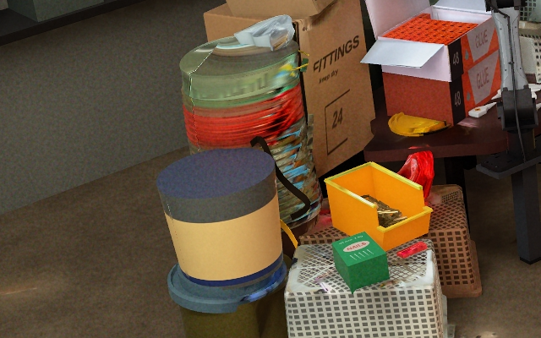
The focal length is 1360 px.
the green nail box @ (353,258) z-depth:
2.92 meters.
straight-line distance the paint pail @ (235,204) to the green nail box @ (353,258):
0.28 meters.
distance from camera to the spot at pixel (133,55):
4.10 meters.
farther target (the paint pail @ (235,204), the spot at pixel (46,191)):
The spot at pixel (46,191).
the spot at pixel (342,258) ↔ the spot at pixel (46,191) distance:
1.41 meters.
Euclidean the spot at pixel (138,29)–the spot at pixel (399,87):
0.96 meters.
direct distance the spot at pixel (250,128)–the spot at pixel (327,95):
0.38 meters.
